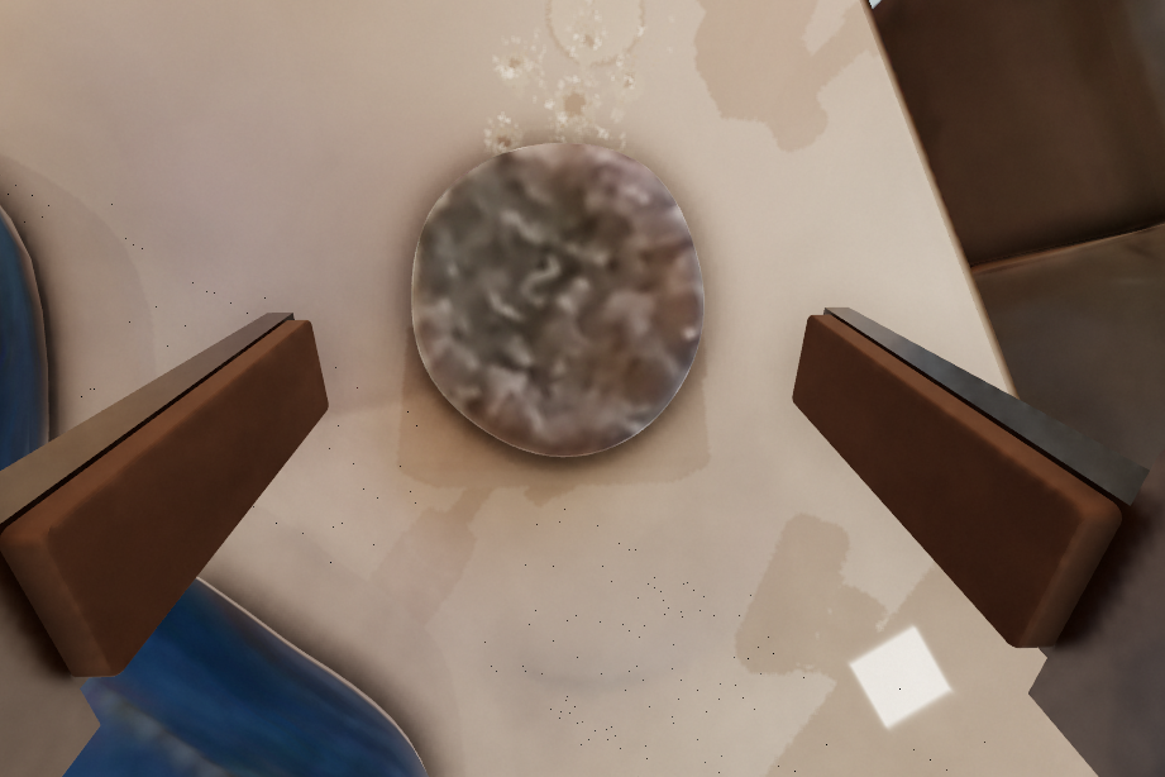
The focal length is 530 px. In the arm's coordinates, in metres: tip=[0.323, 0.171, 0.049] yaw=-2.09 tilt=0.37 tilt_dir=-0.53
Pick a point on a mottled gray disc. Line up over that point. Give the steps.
Mottled gray disc: at (558, 230)
Where the gripper would land: (559, 355)
Offset right in the image ≈ 0.000 m
Offset up in the image ≈ 0.026 m
Image right, in the arm's axes = (cos(yaw), sin(yaw)) = (cos(-2.09), sin(-2.09)) = (-0.496, -0.868)
Image up, in the arm's axes = (-sin(yaw), cos(yaw)) = (0.868, -0.496)
Move = offset right · image right + offset up · image up = 0.000 · (-0.496, -0.868) + 0.026 · (0.868, -0.496) = (0.023, -0.013) m
Target = tip + move = (0.323, 0.171) + (0.023, -0.013) = (0.346, 0.158) m
Length of the move = √(0.023² + (-0.013)²) = 0.026 m
Lined up to begin with (within 0.02 m)? 0.026 ≥ 0.02, so no
